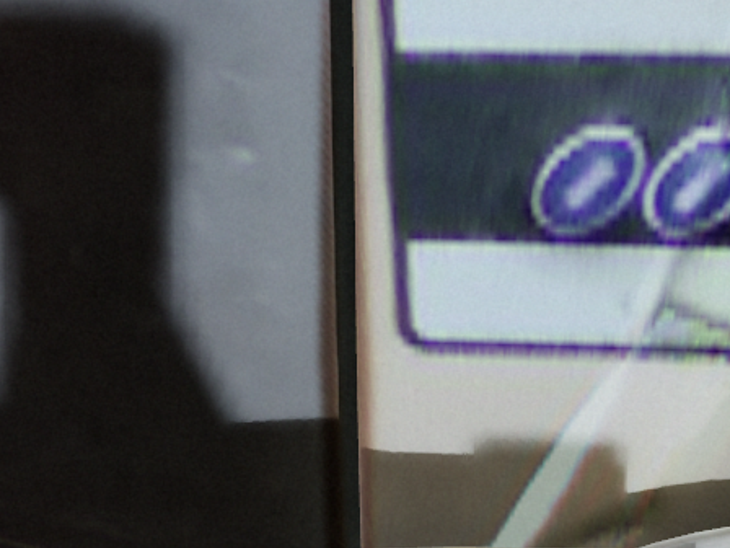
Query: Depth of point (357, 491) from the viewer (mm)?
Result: about 173 mm
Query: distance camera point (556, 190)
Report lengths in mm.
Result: about 125 mm
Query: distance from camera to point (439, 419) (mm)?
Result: about 142 mm
